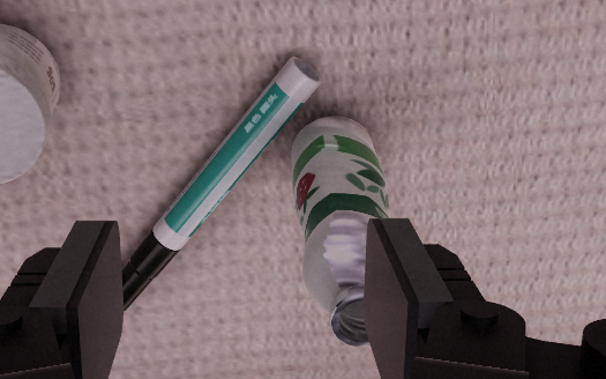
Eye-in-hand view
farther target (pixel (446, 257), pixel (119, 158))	Pixel (119, 158)
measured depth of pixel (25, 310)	11.6cm
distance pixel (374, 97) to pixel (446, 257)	23.4cm
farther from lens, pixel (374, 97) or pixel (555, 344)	Pixel (374, 97)
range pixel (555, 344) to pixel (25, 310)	7.1cm
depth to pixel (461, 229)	41.4cm
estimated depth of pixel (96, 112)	37.3cm
